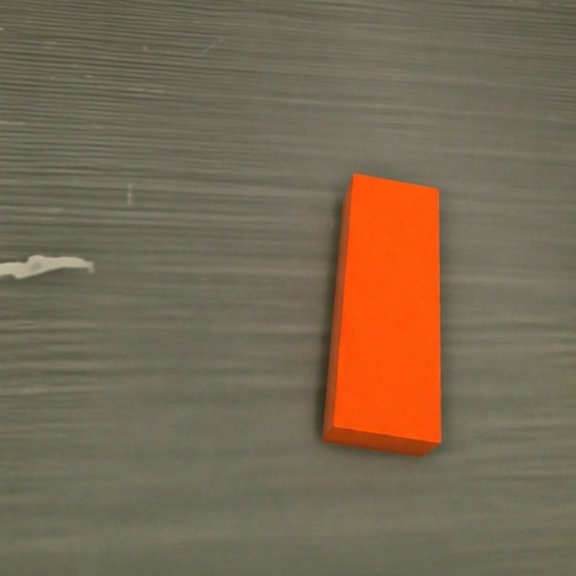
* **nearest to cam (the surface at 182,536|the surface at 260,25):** the surface at 182,536
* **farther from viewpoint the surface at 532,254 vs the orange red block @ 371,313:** the surface at 532,254
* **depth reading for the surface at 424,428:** 6 in
